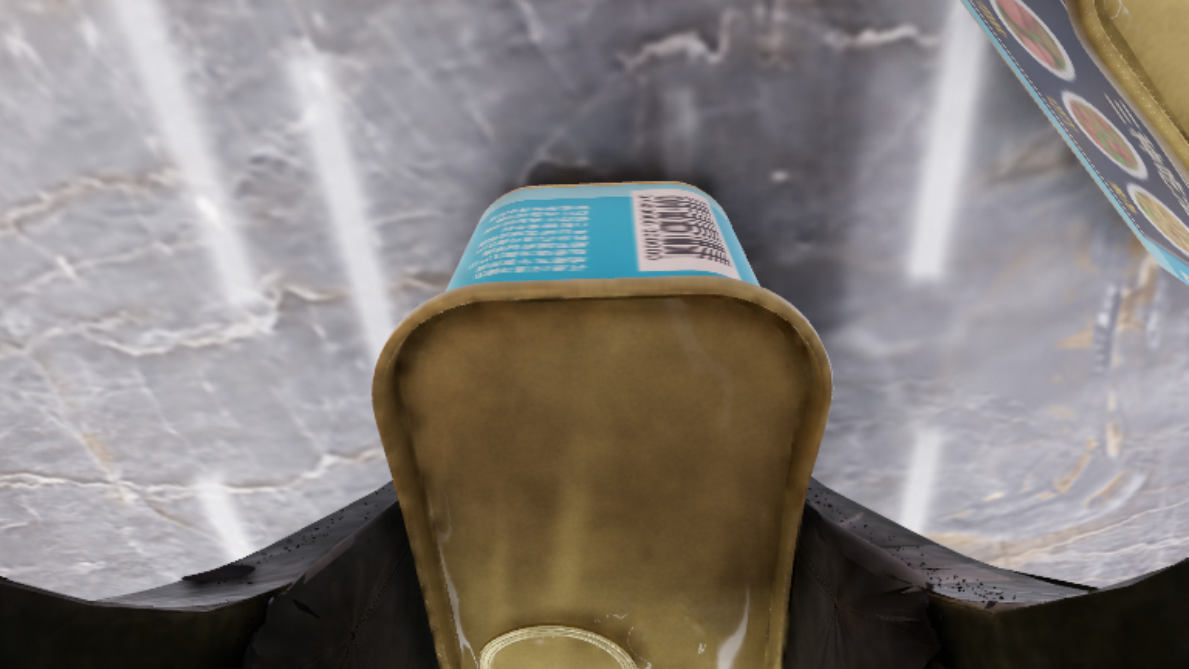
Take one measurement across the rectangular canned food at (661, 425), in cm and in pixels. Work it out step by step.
Physical span: about 5.5 cm
Edge pixels: (376, 425), (826, 425)
Apparent span = 826 - 376 = 450 px
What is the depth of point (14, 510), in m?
0.166
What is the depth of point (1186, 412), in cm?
14.5
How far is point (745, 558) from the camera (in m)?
0.101
